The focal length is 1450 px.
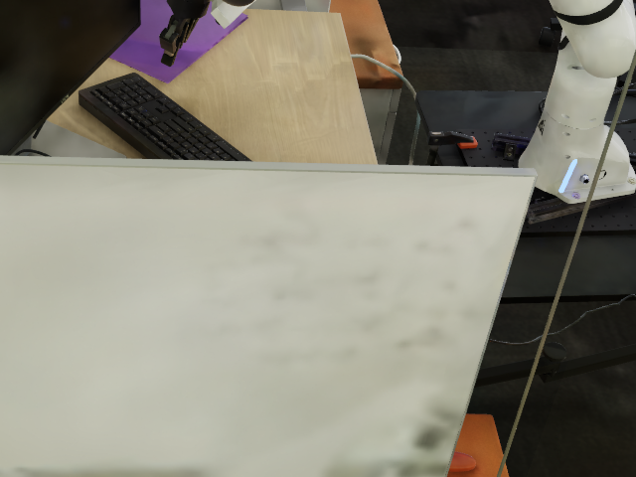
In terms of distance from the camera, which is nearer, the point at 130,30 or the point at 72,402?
the point at 72,402

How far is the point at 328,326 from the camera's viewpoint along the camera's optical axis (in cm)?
190.6

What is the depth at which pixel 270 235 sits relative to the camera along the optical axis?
1.783 meters

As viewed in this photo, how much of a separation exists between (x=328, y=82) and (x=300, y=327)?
998mm

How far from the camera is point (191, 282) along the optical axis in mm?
1820

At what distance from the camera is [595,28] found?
7.838 feet

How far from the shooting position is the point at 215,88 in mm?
2741

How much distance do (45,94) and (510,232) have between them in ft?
2.793

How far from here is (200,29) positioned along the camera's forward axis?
2869 mm

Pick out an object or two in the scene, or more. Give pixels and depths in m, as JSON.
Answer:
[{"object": "black keyboard", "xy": [134, 101], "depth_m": 2.635}]

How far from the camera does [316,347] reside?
75.98 inches

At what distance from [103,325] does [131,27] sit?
0.833 m

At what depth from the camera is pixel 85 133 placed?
2.588 meters

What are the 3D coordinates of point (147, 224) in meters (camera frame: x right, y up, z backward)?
(-0.205, 0.017, -1.745)

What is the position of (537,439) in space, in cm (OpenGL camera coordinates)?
(48.3, -44.3, -319.3)

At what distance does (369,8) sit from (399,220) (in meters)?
1.713

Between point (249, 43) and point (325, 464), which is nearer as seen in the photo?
point (325, 464)

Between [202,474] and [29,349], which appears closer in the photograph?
[29,349]
